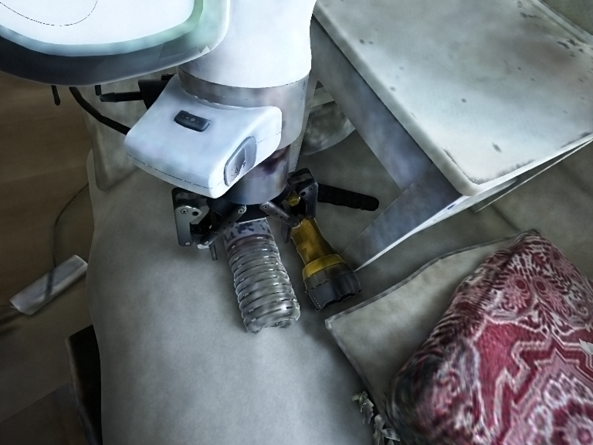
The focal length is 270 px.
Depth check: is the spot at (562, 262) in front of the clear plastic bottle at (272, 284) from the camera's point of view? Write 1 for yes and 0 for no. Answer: 0
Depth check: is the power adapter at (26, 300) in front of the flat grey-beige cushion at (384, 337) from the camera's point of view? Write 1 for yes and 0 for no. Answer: 0
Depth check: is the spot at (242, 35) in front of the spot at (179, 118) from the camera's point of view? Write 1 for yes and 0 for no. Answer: 1
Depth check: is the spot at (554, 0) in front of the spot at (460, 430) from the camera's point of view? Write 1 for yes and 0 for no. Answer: 0
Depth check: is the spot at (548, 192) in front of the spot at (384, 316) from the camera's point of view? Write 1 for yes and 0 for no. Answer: 0
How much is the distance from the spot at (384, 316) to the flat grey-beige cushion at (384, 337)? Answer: Going straight from the spot at (384, 316) to the flat grey-beige cushion at (384, 337) covers 1 inch.
